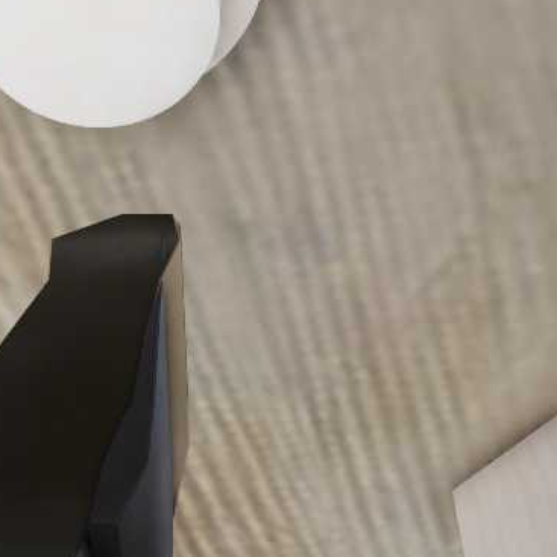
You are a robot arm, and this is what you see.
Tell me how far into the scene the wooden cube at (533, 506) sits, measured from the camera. 7.8 in.
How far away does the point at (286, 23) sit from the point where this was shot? 6.1 in.
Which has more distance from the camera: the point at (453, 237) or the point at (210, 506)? The point at (210, 506).
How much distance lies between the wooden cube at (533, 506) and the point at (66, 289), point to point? 5.4 in.
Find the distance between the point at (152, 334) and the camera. 3.1 in.
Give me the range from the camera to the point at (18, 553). 2.5 in.
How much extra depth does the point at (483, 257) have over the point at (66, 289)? 3.9 in.
